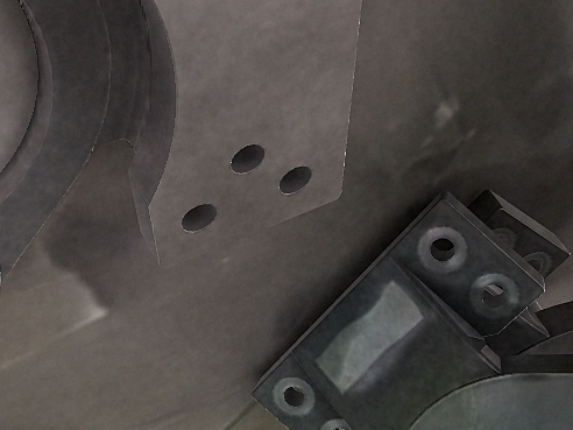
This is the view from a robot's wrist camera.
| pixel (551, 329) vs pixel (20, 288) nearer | Pixel (20, 288) |
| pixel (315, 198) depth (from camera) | 0.26 metres |
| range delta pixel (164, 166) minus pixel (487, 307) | -0.16 metres |
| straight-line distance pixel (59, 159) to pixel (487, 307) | 0.22 metres |
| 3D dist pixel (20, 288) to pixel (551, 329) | 0.27 metres |
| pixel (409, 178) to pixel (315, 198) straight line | 0.11 metres |
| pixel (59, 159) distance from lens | 0.22 metres |
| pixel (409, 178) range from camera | 0.36 metres |
